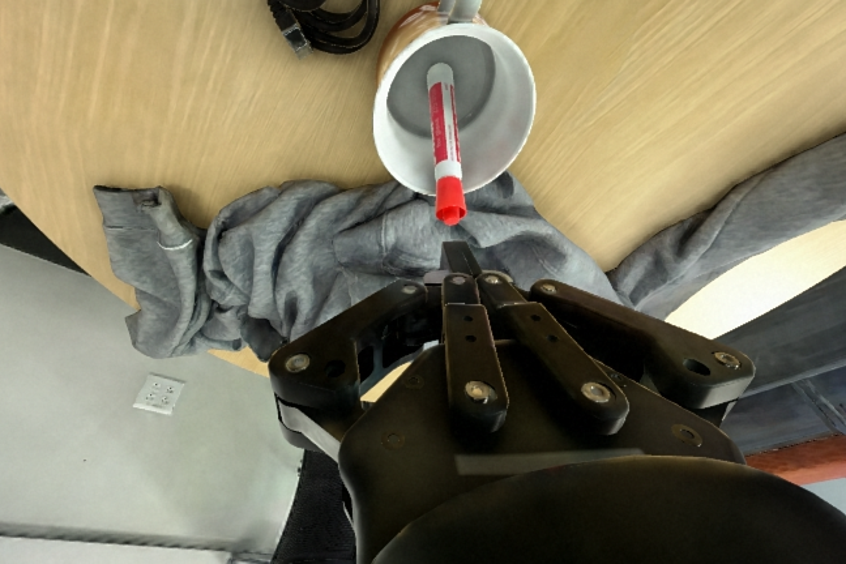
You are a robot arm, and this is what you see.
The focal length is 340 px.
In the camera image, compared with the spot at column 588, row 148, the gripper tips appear lower.
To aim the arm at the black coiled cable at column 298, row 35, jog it 88 mm left and 102 mm up.
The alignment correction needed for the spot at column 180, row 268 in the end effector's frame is 227 mm left and 75 mm down.
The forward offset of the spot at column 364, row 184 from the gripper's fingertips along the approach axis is 175 mm.
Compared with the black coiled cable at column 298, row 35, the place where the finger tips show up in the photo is lower.
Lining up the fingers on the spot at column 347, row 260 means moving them 70 mm left and 69 mm down.
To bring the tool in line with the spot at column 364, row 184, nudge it left.
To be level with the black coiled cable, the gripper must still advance 123 mm.
